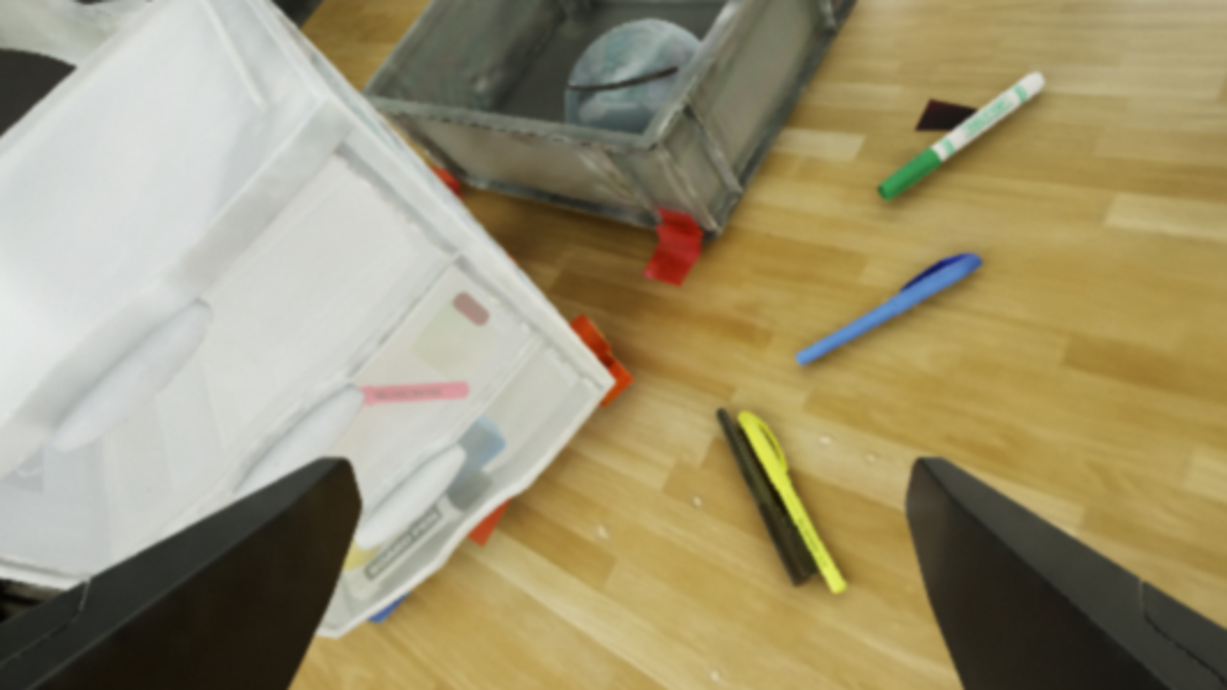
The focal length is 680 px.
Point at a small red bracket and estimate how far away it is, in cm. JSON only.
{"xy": [670, 271], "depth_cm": 57.1}
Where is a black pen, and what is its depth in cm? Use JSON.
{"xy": [792, 559], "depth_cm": 41.1}
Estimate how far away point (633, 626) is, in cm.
44.8
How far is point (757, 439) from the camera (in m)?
0.458
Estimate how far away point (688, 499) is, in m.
0.473
